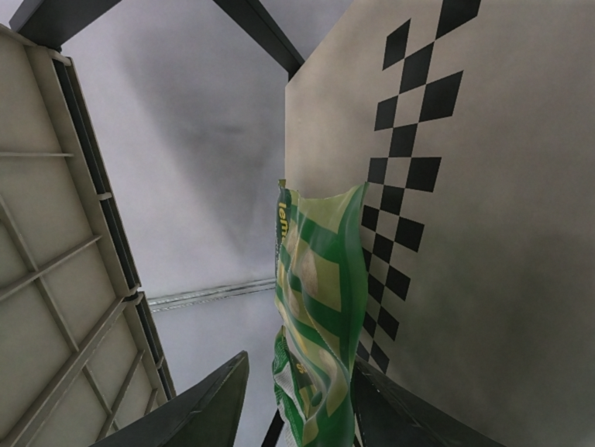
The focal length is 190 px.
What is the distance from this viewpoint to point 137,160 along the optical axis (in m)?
0.29

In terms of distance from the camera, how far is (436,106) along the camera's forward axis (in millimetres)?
64

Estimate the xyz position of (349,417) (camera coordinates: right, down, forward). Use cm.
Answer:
(2.1, 7.7, 7.5)

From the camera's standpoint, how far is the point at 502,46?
4.8 centimetres

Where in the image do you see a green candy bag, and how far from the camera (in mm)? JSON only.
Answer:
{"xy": [323, 232], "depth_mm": 77}

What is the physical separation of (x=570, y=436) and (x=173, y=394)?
1.417 ft

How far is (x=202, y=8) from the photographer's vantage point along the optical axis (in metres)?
0.20

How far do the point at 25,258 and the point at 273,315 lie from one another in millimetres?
558

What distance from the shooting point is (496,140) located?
5.1 cm

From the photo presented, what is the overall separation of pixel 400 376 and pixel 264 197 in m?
0.36

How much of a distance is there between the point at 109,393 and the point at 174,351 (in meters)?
0.39

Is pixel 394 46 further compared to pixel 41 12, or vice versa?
pixel 41 12

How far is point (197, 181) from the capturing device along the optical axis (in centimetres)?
33.7

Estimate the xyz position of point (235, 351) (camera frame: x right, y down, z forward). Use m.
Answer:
(-0.174, 0.355, 0.520)

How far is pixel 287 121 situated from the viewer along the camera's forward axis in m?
0.22

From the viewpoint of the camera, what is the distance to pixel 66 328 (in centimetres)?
14.4

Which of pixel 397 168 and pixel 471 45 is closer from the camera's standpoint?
pixel 471 45

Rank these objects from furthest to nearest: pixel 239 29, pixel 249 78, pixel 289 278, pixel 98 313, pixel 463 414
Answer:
pixel 249 78, pixel 239 29, pixel 98 313, pixel 289 278, pixel 463 414
